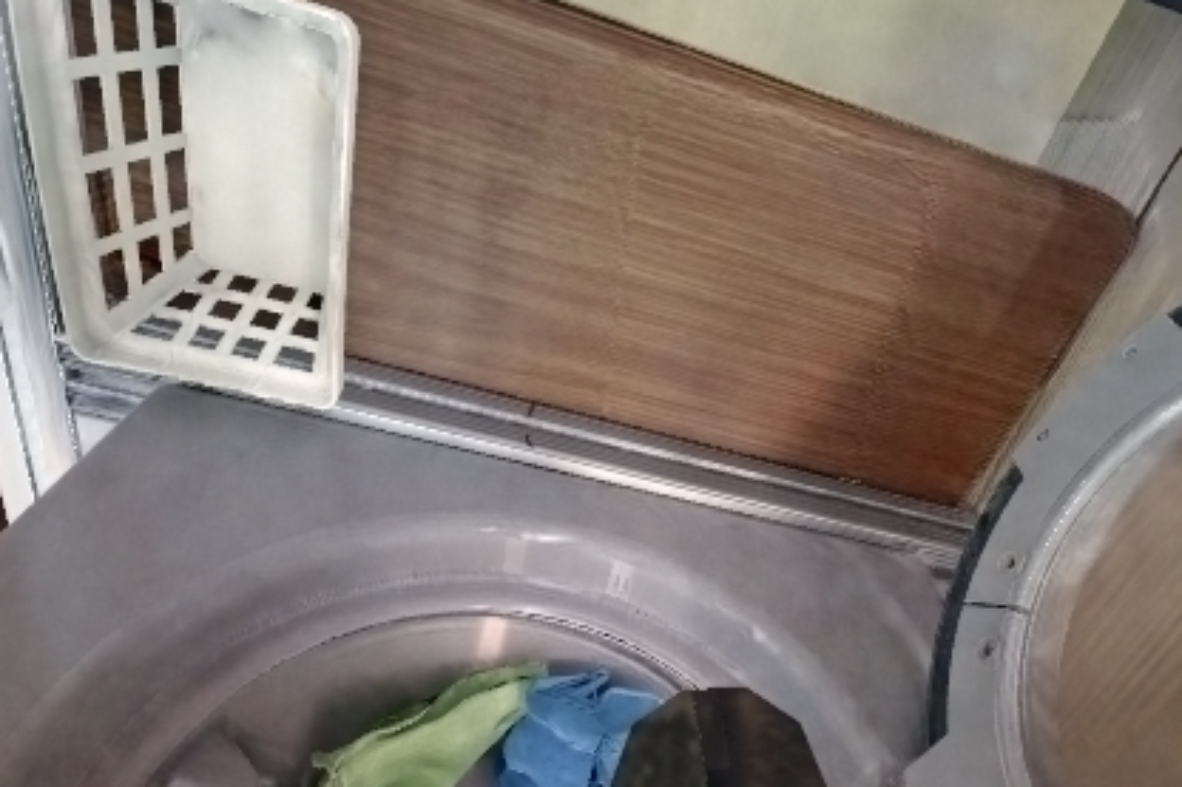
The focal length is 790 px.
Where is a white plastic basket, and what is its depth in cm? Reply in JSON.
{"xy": [248, 106], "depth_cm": 31.4}
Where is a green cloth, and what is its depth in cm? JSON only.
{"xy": [444, 745], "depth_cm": 31.9}
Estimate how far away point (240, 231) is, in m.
0.343
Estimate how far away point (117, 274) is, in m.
0.355
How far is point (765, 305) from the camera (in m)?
0.367
